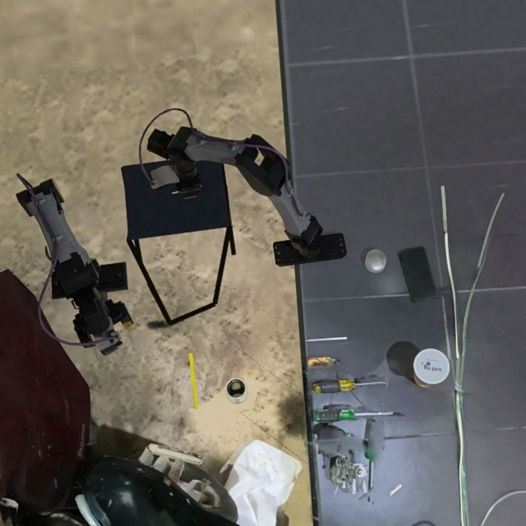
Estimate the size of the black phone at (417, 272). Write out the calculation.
Actual size ≈ 15.7 cm
Edge pixels: (410, 248), (425, 300)
Size in the image = √((425 − 410)² + (300 − 248)²) = 54 px
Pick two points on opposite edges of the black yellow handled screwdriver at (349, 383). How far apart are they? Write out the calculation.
Actual size ≈ 19.9 cm
Edge pixels: (311, 387), (386, 381)
Size in the image = √((386 − 311)² + (387 − 381)²) = 75 px
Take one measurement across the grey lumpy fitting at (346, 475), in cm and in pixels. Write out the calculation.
Actual size ≈ 9.4 cm
Edge pixels: (329, 475), (365, 475)
Size in the image = 365 − 329 = 36 px
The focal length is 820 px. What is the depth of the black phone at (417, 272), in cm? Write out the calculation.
Depth = focal length × actual size / size in the image = 820 × 15.7 / 54 = 238.4 cm
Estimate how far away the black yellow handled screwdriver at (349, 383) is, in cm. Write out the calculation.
Depth = focal length × actual size / size in the image = 820 × 19.9 / 75 = 217.6 cm
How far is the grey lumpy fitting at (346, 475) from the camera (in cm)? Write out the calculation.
Depth = focal length × actual size / size in the image = 820 × 9.4 / 36 = 214.1 cm
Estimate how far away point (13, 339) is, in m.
1.905
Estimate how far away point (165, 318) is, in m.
2.302
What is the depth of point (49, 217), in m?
1.881
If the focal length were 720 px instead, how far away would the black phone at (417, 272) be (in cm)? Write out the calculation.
Depth = focal length × actual size / size in the image = 720 × 15.7 / 54 = 209.3 cm
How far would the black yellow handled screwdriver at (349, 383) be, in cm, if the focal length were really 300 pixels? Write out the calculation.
Depth = focal length × actual size / size in the image = 300 × 19.9 / 75 = 79.6 cm
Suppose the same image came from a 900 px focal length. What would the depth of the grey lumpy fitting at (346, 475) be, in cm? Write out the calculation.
Depth = focal length × actual size / size in the image = 900 × 9.4 / 36 = 235.0 cm
